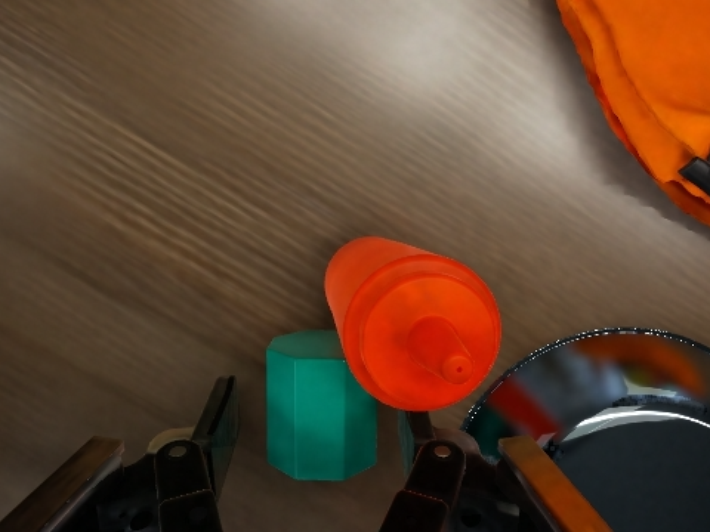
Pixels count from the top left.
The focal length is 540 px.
**Question:** L/R offset to the spot at pixel (255, 172) from the tips?
**Answer:** left by 2.4 centimetres

**Question:** Does aligning the hand with the spot at pixel (147, 84) involve moving right? (yes/no)
**Answer:** no

**Question:** tcp to the spot at pixel (147, 84) along the approach axis, how far
**Answer:** 3.8 centimetres

